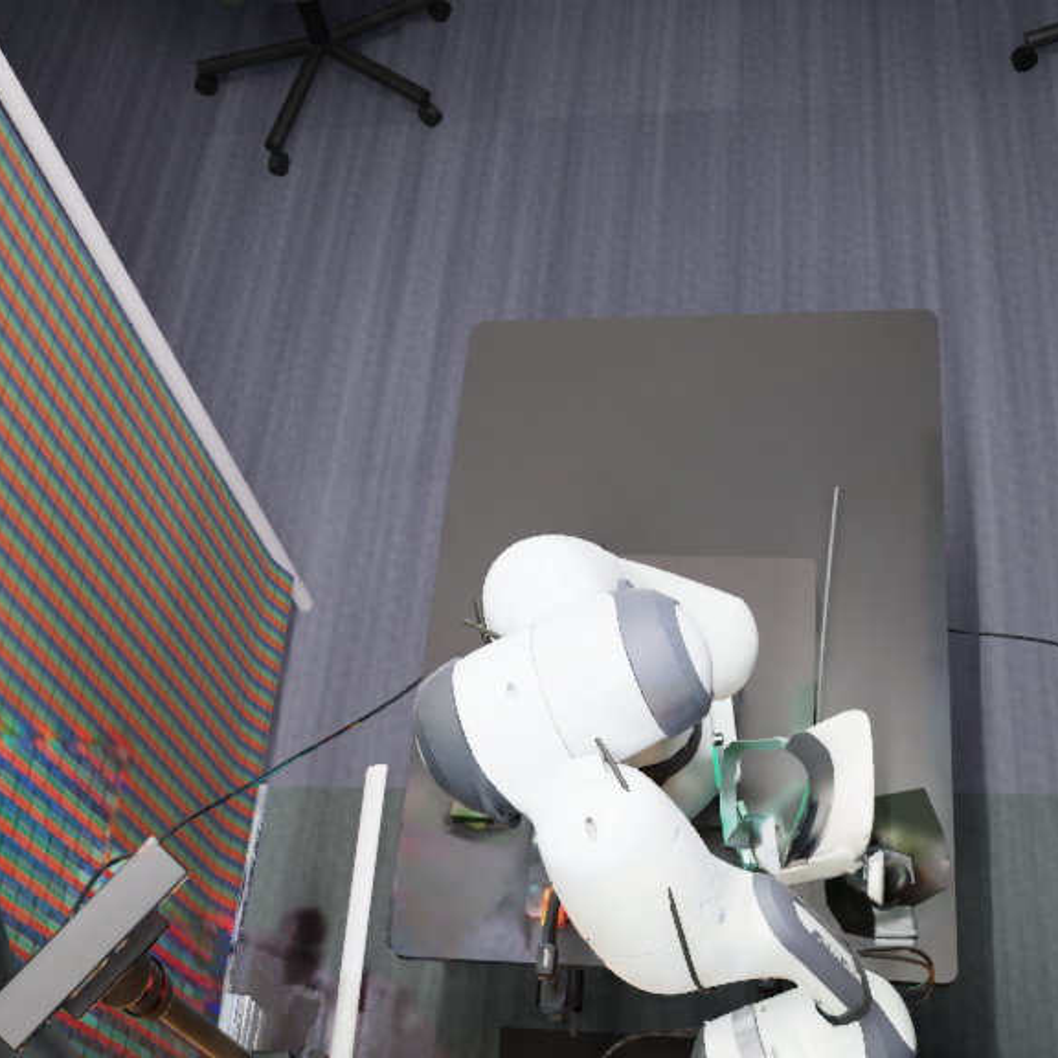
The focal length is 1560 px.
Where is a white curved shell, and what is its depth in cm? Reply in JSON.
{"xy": [840, 755], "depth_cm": 152.9}
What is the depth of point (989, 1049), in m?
2.376
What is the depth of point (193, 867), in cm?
239.4
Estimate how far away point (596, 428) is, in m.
2.049
